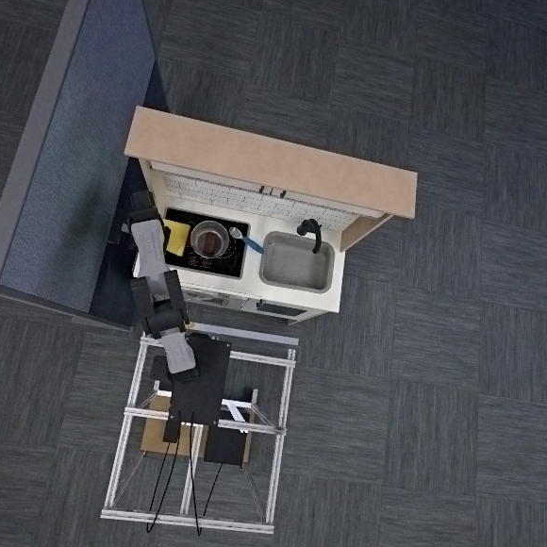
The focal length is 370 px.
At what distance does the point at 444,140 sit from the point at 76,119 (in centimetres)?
209.9

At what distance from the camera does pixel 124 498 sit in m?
1.586

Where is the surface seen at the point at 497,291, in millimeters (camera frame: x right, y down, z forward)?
(1272, 105, 2145)

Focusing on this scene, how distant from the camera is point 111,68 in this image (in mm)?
1080

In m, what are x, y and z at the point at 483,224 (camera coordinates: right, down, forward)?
(1.233, -0.285, 2.223)

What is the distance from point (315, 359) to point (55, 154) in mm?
1423

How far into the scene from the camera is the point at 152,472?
64.05 inches

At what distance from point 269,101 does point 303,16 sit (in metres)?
0.647

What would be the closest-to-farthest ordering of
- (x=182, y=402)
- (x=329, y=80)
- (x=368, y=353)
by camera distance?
(x=182, y=402) < (x=368, y=353) < (x=329, y=80)

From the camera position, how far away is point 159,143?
77.7 centimetres

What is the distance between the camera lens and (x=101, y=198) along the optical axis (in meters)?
1.159

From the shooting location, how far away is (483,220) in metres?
2.230

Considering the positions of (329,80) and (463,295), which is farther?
(329,80)

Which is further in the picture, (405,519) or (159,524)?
(405,519)

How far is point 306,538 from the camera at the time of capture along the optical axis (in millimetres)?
1688

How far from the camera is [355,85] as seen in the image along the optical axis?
2.264 metres

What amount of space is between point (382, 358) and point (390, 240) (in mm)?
651
